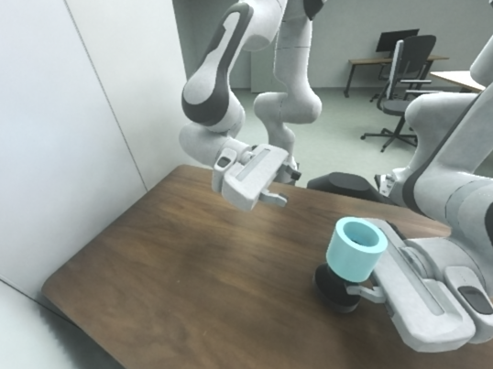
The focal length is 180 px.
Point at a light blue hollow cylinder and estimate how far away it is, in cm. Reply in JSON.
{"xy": [352, 254], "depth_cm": 25.7}
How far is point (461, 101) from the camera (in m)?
0.48
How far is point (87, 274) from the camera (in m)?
0.45
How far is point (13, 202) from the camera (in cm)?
38.0
